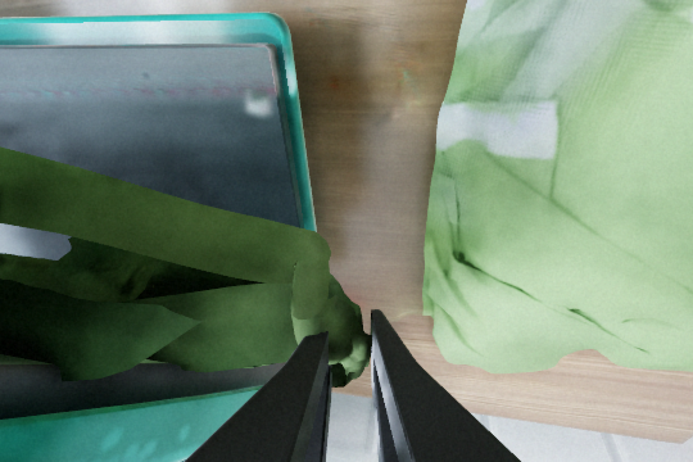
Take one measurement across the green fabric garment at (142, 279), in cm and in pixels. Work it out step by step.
Physical size ≈ 4.6 cm
Opposite edges: (109, 375), (172, 196)
Size in the image = √((172 − 109)² + (375 − 196)²) = 190 px
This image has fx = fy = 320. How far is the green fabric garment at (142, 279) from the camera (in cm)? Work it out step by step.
Depth = focal length × physical size ÷ size in the image = 320 × 4.6 ÷ 190 = 7.7 cm
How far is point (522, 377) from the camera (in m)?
0.35
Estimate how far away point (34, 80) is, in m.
0.17
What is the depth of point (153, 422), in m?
0.09
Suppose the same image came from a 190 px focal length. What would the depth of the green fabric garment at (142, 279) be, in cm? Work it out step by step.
Depth = focal length × physical size ÷ size in the image = 190 × 4.6 ÷ 190 = 4.6 cm
